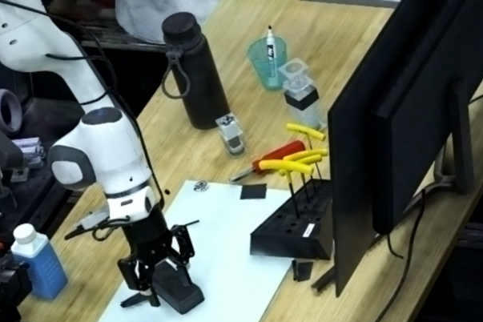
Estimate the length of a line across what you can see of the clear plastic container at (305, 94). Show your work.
True span ≈ 6.2 cm
Opposite edges: (286, 101), (317, 91)
Span in pixels = sqrt((317 - 286)^2 + (101 - 91)^2) = 33 px
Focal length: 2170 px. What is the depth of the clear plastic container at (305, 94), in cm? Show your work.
Distance = focal length * true span / span in pixels = 2170 * 6.2 / 33 = 407.7 cm
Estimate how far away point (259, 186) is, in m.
4.02
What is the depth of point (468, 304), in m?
4.70
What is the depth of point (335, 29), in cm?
432.7
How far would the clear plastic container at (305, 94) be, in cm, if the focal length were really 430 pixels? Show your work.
Distance = focal length * true span / span in pixels = 430 * 6.2 / 33 = 80.8 cm
